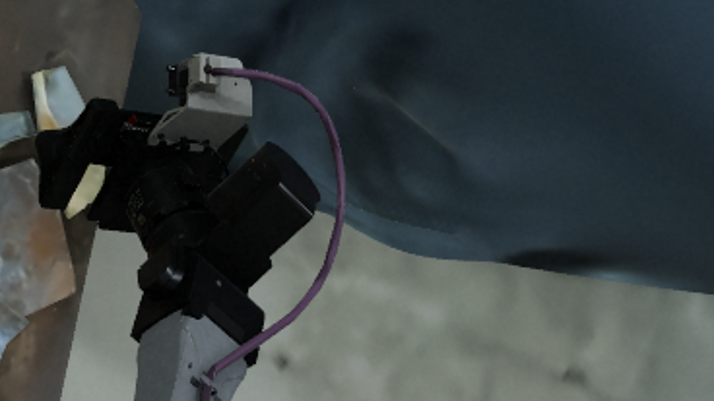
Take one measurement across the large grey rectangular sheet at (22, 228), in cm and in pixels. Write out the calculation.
Physical span ≈ 11.1 cm
Edge pixels: (6, 166), (44, 307)
Span in the image = √((44 − 6)² + (307 − 166)²) = 146 px
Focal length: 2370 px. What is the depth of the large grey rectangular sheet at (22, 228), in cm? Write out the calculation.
Depth = focal length × physical span ÷ span in the image = 2370 × 11.1 ÷ 146 = 180.2 cm
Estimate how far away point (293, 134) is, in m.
2.127
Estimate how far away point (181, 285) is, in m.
1.600
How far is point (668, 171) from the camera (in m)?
1.986
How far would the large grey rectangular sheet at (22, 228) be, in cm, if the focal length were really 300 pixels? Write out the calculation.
Depth = focal length × physical span ÷ span in the image = 300 × 11.1 ÷ 146 = 22.8 cm
